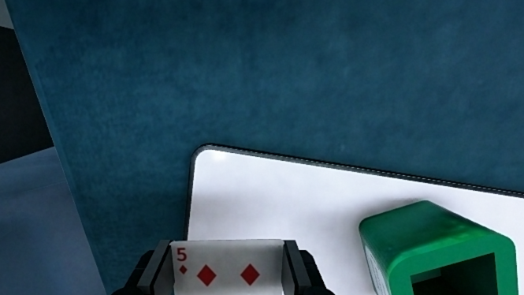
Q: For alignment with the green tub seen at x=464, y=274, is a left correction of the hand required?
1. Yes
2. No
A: 2
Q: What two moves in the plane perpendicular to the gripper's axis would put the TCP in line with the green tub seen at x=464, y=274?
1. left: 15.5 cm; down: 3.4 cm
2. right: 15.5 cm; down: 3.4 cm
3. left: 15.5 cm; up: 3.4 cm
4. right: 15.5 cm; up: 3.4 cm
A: 2
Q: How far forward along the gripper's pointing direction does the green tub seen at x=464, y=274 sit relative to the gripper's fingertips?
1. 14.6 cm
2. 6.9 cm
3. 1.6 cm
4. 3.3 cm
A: 4
